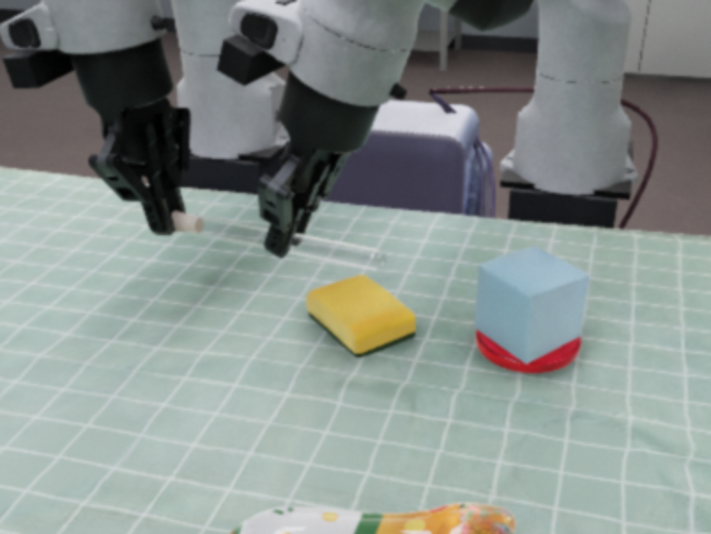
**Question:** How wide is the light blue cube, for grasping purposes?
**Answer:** approximately 9.8 cm

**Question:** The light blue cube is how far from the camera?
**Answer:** approximately 67.3 cm

